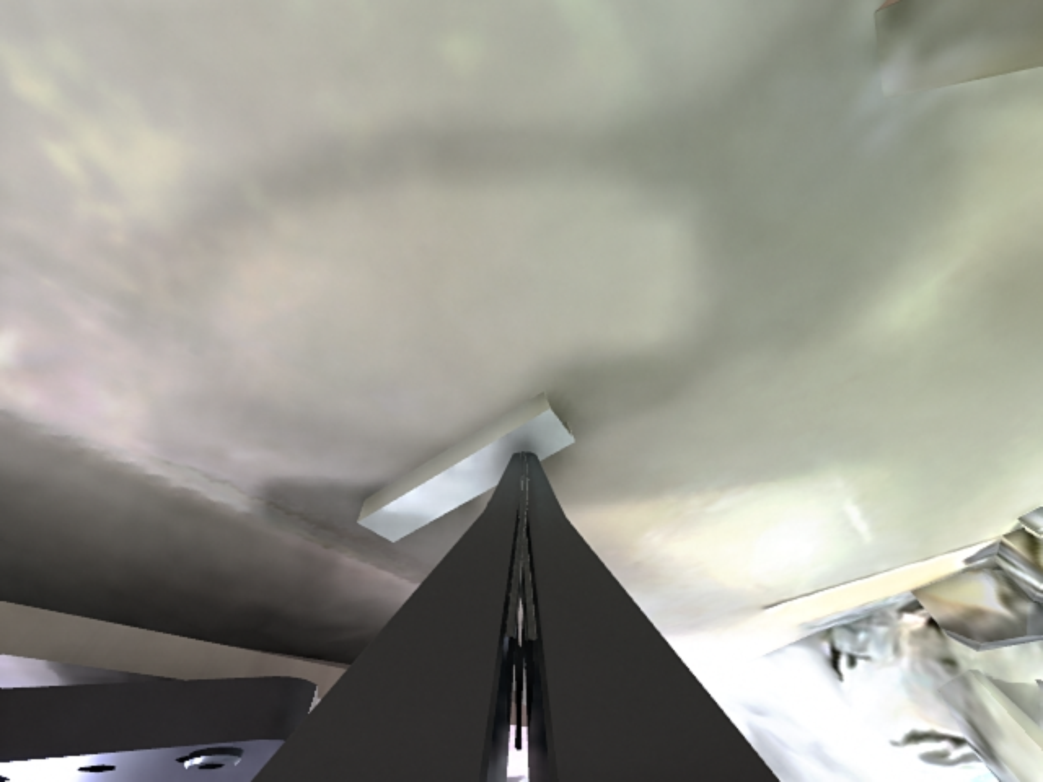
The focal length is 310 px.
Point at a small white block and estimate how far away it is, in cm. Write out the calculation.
Position in the image: (455, 484)
Endpoints: (448, 449), (476, 496)
Size in the image = √((476 - 448)² + (496 - 449)²) = 55 px
Actual size ≈ 1.9 cm
Depth = focal length × actual size / size in the image = 310 × 1.9 / 55 = 10.7 cm
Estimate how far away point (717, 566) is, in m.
0.177
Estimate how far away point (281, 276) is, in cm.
7.0
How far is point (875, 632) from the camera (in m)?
0.265
